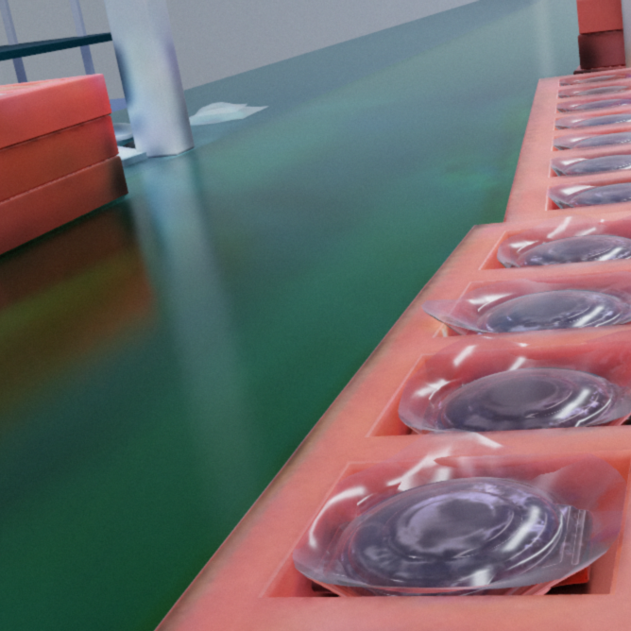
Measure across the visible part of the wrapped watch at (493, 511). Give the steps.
Actual size ≈ 6.5 cm
Edges: (319, 513), (623, 510)
Size in the image = √((623 − 319)² + (513 − 510)²) = 304 px
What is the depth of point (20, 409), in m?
0.412
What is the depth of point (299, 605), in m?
0.206
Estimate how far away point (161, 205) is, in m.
0.789
